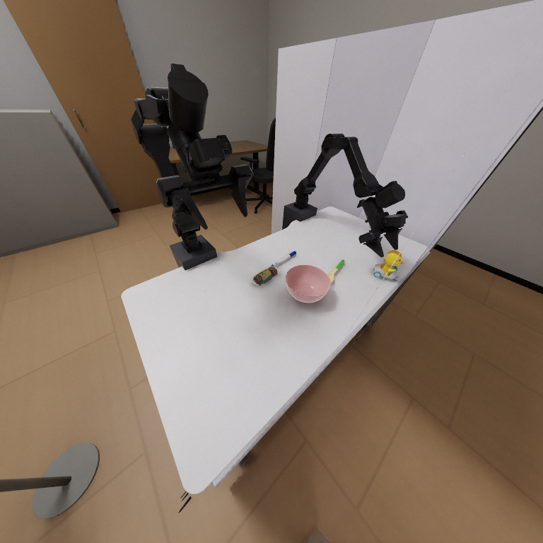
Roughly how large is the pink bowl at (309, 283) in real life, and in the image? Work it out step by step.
Real size ≈ 14.7 cm
Opposite edges: (286, 283), (330, 283)
Size in the image = 330 − 286 = 44 px
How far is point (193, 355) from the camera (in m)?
0.484
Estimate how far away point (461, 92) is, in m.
0.642
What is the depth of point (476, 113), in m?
0.635
